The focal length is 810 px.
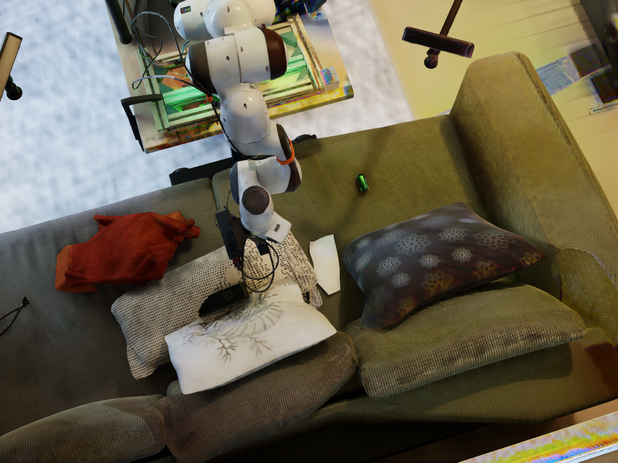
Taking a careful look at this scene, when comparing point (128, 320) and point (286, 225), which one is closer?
point (286, 225)

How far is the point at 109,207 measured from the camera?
2.593 m

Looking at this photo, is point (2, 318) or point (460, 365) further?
point (2, 318)

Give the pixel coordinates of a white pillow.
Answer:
(226, 360)

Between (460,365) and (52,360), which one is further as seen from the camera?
(52,360)

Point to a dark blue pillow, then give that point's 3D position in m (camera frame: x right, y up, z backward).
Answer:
(395,277), at (0.239, -0.128, -2.232)

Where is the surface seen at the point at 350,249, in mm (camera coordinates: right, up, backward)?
(128, -55, -2504)

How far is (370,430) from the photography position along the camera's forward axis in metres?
2.498

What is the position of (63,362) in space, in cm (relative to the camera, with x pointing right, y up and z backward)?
(-74.1, -39.4, -243.9)

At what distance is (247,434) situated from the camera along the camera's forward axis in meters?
2.017

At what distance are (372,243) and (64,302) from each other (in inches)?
38.01

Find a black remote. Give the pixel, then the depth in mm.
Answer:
(228, 296), 2336 mm

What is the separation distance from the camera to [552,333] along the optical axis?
202.6 cm

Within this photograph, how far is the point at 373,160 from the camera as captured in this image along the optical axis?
2.637m

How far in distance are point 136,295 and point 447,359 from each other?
92.7 cm

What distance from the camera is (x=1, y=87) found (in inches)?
67.51

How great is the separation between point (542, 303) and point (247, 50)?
1.018 m

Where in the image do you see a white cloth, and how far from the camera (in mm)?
[324, 263], 2539 mm

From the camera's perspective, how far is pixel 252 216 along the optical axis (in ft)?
6.519

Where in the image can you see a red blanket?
(130, 261)

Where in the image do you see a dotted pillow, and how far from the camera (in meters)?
(153,309), 2.336 meters

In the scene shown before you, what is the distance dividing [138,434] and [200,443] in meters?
0.163

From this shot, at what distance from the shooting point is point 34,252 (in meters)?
2.537
